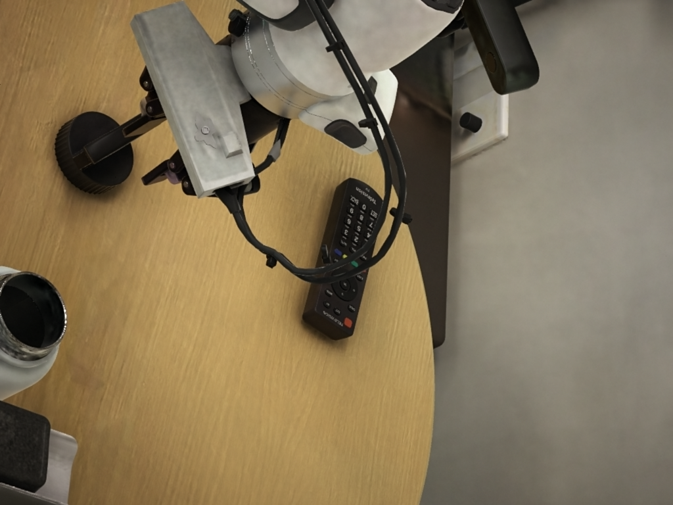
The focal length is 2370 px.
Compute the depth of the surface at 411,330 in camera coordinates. 2.21 m
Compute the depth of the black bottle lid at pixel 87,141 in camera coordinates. 2.00 m
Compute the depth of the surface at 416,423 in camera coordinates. 2.18 m
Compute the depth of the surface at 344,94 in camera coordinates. 1.62 m
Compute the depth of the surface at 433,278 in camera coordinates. 2.66 m
